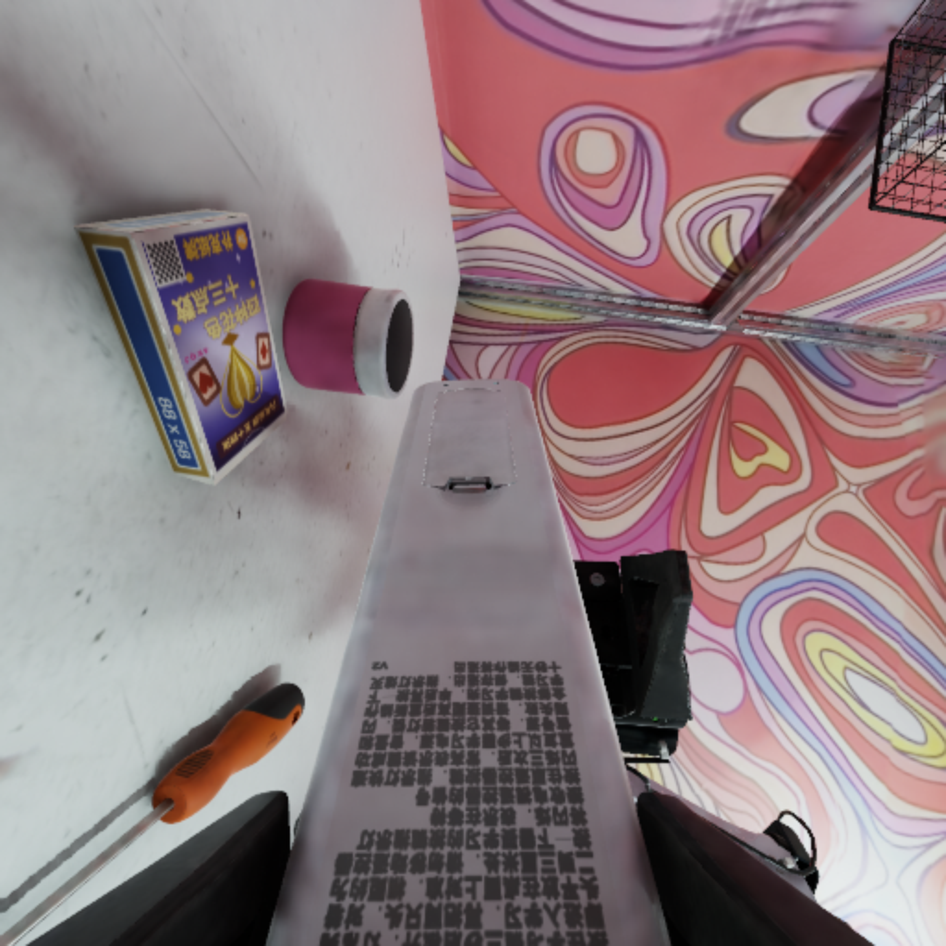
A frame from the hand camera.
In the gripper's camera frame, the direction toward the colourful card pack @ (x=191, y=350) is up.
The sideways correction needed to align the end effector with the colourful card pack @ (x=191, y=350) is ten centimetres left.
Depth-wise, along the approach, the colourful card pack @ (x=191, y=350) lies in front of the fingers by nine centimetres.
